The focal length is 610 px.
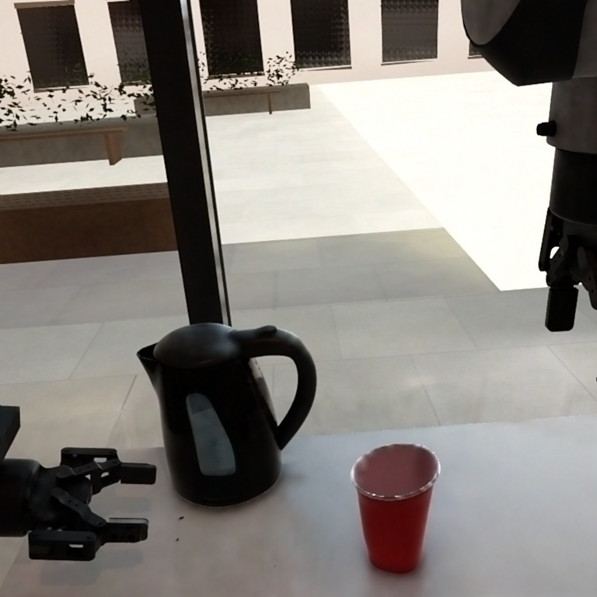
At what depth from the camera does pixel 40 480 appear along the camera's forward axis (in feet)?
2.03

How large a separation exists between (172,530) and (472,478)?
0.39 meters

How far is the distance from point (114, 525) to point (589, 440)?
25.59 inches

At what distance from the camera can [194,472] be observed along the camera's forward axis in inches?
29.82

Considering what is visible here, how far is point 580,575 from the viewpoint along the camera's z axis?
65.0cm

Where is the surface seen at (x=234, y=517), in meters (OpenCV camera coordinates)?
(-0.081, 0.277, 0.767)

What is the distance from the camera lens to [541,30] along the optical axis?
0.26 meters

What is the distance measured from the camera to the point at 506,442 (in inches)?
34.09

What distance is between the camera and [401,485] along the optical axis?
69.9cm

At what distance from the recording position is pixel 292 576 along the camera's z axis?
676 mm

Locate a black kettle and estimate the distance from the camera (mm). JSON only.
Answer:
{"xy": [196, 406], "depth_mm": 726}

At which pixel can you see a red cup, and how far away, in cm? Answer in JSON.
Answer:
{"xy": [389, 539], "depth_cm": 64.2}

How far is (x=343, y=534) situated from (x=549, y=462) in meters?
0.31

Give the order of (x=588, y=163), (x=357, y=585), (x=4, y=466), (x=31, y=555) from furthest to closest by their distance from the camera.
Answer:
(x=357, y=585) > (x=4, y=466) > (x=31, y=555) > (x=588, y=163)

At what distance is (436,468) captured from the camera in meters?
0.64

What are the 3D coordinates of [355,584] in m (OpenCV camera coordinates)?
(0.062, 0.312, 0.659)

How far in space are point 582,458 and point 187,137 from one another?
0.68m

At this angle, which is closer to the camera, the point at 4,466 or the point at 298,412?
the point at 4,466

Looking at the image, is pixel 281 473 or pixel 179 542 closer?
pixel 179 542
